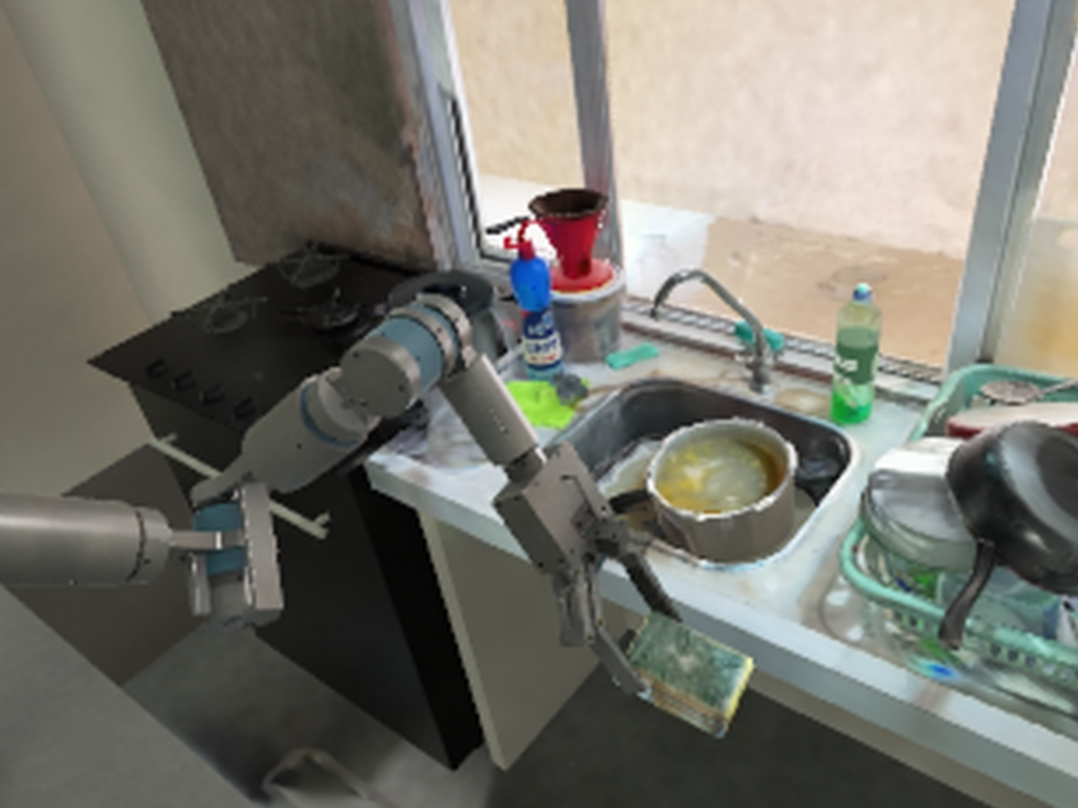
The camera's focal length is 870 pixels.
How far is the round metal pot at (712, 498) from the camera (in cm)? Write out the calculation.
True span ≈ 24.1 cm
Edge pixels: (627, 489), (794, 489)
Span in the image = 794 - 627 = 167 px
Depth = focal length · true span / span in the image = 870 · 24.1 / 167 = 125.6 cm
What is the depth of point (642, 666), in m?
0.78
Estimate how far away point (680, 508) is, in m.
1.28
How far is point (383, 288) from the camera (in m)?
1.83
